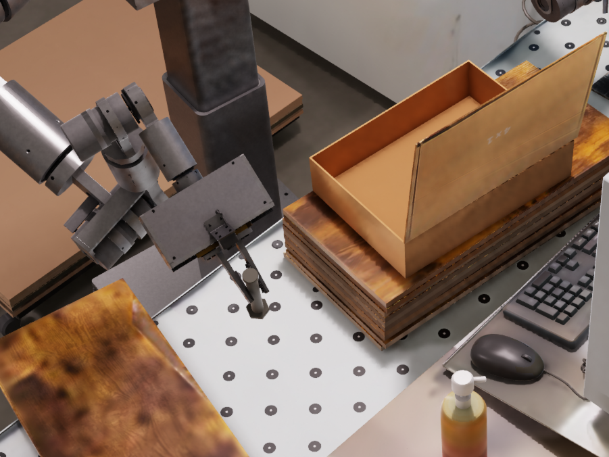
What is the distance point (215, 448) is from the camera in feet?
7.301

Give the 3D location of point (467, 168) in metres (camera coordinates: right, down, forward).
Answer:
(0.246, -0.090, 2.161)

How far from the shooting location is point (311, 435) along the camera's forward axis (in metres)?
2.243

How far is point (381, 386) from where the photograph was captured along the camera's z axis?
229.7cm

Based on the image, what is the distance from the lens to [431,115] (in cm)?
251.4

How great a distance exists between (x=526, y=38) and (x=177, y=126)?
2.336 ft

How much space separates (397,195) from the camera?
240.1 centimetres

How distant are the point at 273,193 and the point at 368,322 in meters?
0.618

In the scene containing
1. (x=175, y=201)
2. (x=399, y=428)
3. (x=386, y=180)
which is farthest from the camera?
(x=386, y=180)

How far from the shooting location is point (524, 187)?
233.8 cm

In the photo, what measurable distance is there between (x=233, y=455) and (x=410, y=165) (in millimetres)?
590

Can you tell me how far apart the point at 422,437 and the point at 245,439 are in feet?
1.018

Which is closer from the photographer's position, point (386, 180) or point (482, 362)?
point (482, 362)

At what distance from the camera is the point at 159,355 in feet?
7.731

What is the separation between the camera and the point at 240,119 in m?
2.704

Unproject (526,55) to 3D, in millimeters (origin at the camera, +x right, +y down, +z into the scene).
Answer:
(435, -338, 2805)

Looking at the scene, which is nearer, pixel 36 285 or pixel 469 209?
pixel 469 209
